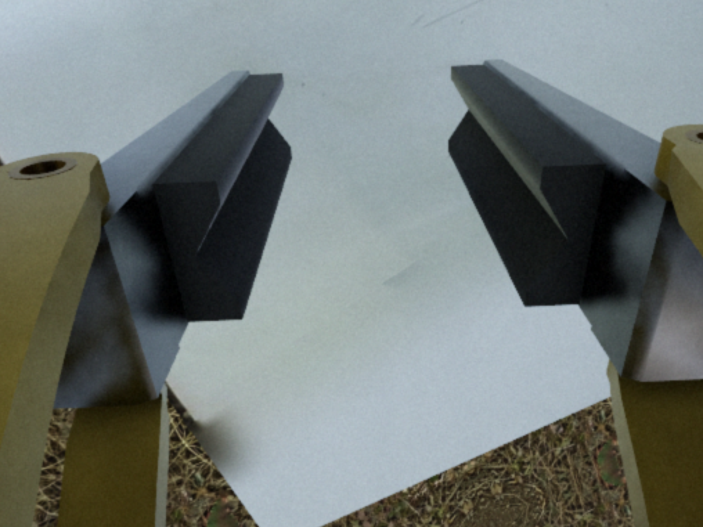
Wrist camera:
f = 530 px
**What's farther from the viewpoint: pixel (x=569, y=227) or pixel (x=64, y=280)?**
pixel (x=569, y=227)

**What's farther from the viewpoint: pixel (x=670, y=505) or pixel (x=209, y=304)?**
pixel (x=209, y=304)

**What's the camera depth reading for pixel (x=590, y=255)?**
approximately 6.7 cm

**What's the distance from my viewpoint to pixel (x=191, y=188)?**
approximately 6.3 cm

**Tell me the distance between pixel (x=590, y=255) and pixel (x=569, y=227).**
approximately 0.5 cm

